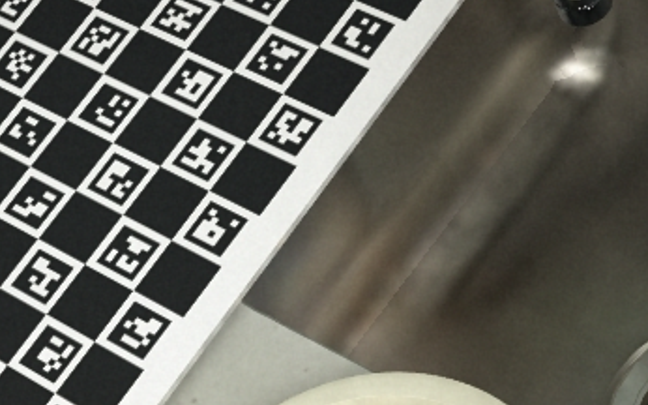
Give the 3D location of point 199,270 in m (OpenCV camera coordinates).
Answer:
(-0.058, 0.032, 1.117)

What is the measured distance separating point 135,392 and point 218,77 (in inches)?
6.84

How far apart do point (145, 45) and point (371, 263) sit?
16.4 centimetres

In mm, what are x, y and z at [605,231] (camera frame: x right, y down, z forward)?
(144, 15, 1246)

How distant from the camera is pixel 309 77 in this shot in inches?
45.70

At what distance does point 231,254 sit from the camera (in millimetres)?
1117

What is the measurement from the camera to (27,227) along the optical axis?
1.161 meters

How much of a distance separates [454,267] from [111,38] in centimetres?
21.5

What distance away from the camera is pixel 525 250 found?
1255 mm

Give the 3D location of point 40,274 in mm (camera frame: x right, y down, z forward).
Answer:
(-135, 34, 1143)

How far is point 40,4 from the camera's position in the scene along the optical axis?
4.063 ft

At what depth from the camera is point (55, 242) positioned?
3.776 ft

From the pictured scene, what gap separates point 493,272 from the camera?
4.112 ft

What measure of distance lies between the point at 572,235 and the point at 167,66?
22.9 cm

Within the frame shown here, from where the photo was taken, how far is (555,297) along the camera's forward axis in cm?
123.3

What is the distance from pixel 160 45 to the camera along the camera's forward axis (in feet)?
3.935
